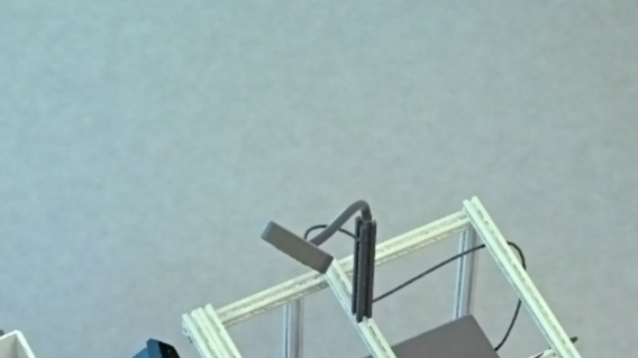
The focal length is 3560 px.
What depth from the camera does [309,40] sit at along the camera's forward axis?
5.546 m

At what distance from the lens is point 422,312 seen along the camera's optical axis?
17.226ft

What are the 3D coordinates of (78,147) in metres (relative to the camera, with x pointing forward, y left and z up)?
(5.417, 0.367, 0.048)

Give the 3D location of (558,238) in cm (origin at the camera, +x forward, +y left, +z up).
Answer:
(533.3, -35.9, -8.9)

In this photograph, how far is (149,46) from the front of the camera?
18.155 feet

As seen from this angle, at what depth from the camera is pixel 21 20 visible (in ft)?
18.239

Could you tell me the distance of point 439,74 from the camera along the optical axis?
216.98 inches

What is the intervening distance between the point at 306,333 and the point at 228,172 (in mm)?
315

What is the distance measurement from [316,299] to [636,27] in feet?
2.366

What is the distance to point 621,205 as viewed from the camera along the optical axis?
5371 millimetres

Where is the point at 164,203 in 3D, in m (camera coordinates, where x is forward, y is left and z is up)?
(5.358, 0.233, -0.037)

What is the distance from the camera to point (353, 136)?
17.843 ft

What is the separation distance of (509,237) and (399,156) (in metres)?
0.220

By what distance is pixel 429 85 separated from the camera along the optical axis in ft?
18.039

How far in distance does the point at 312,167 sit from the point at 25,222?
44.5cm

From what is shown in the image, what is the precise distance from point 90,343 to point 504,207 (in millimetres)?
666

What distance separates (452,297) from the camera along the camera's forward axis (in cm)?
526.7
